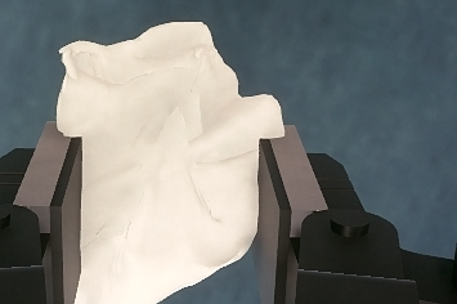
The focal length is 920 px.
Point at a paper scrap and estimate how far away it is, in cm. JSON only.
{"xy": [134, 124], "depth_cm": 14.9}
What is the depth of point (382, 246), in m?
0.112
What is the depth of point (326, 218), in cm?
11.9
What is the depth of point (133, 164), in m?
0.149
